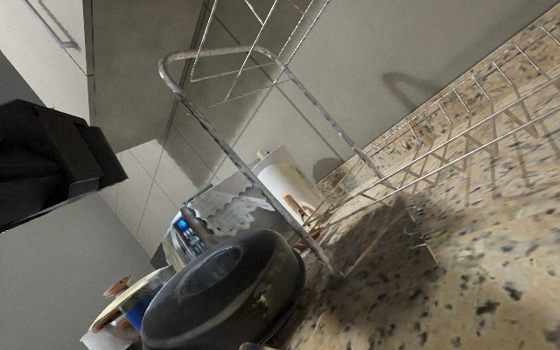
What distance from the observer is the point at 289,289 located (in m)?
0.345

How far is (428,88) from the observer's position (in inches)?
21.34

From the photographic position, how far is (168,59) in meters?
0.358

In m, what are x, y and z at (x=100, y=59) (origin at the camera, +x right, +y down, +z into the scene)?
(-0.496, -0.317, 0.689)

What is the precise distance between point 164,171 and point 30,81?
66.3 centimetres

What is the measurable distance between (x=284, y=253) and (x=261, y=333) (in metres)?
0.108

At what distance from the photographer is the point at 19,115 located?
0.237 meters

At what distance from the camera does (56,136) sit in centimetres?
25.9

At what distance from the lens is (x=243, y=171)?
34.2 cm

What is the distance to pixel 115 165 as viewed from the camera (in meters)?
0.363

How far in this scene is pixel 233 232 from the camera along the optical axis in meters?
0.651

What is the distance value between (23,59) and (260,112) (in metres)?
0.949

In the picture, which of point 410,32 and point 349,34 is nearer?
point 410,32

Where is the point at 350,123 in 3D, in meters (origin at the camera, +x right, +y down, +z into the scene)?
(0.191, -0.139, 0.678)

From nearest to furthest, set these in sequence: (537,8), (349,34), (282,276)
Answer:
(282,276)
(537,8)
(349,34)

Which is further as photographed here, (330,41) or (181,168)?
(181,168)

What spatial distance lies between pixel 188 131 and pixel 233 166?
0.278m
